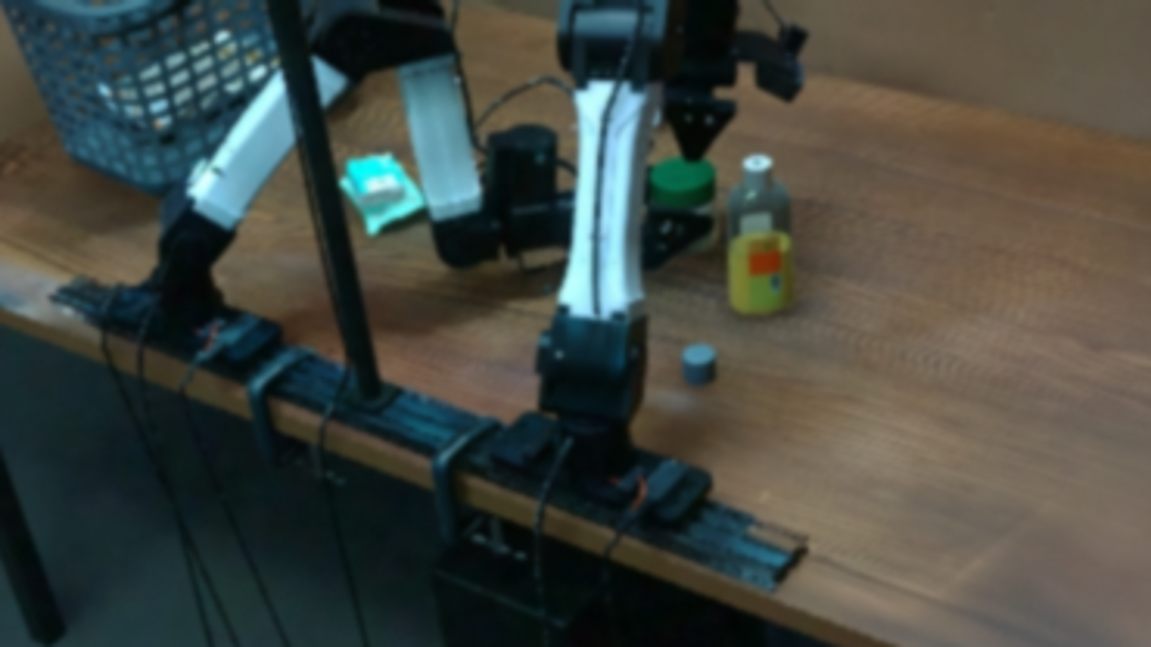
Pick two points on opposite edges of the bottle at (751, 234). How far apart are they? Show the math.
Actual size ~ 5.8 cm
Opposite edges: (727, 234), (789, 234)
Size in pixels = 789 - 727 = 62 px
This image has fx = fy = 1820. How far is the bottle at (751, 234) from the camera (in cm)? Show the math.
Distance = focal length * actual size / size in pixels = 1820 * 5.8 / 62 = 170.3 cm
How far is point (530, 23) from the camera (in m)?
2.386
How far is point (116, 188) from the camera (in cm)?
220.7
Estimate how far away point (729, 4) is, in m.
1.706
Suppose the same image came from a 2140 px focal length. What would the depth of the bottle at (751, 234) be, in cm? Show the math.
Distance = focal length * actual size / size in pixels = 2140 * 5.8 / 62 = 200.2 cm
